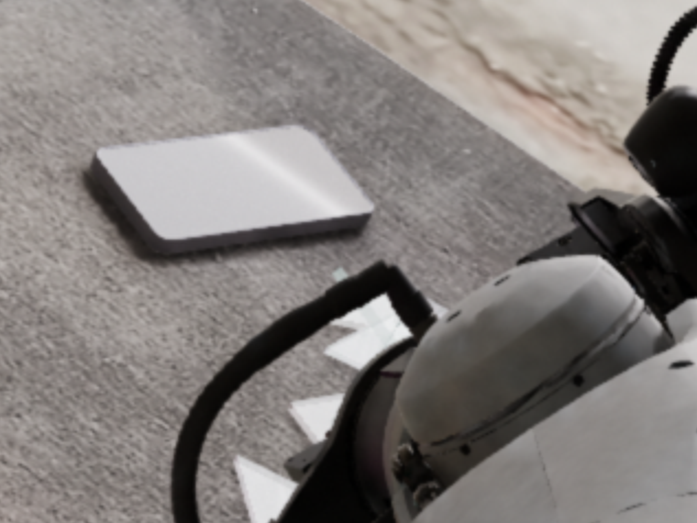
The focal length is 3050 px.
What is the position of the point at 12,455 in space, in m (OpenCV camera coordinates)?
(-0.161, 0.093, 1.456)

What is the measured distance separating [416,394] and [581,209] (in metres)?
0.45

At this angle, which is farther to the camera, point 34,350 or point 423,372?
point 34,350

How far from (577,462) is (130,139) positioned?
98.3cm

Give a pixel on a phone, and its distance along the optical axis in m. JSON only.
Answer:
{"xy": [216, 183], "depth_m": 1.671}

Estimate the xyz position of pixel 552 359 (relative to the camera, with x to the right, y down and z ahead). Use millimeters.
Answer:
(54, 26, 811)

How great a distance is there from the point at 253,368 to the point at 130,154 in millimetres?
758

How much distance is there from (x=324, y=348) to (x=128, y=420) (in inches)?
5.74

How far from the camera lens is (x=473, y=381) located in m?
0.81

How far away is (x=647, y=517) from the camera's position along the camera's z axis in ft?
2.24

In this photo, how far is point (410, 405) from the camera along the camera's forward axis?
0.83 metres

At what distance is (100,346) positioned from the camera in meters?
1.54

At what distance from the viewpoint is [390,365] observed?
3.217 ft

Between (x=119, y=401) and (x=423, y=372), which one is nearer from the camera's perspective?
(x=423, y=372)

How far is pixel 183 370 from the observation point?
1554mm

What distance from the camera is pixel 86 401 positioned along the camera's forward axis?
1507mm

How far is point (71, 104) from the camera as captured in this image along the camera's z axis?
1694mm

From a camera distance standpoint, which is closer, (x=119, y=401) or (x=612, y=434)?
(x=612, y=434)
